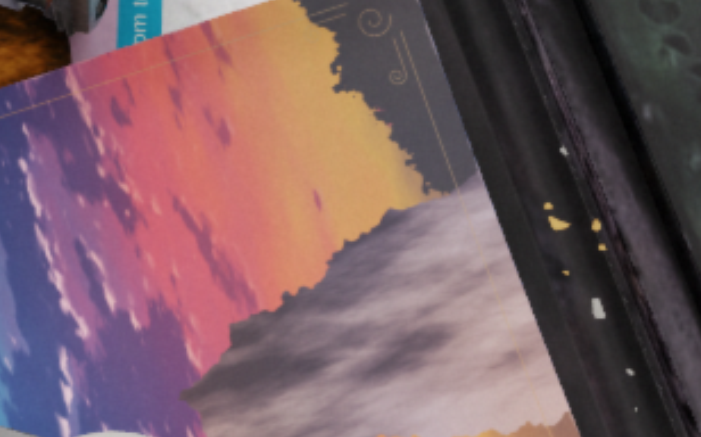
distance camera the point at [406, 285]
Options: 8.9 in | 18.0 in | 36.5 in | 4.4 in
18.0 in

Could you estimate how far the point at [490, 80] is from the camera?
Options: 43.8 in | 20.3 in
20.3 in

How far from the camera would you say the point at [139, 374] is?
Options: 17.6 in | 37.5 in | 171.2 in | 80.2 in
17.6 in

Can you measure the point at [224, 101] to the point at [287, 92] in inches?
0.5 in

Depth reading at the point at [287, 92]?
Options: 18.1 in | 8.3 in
18.1 in

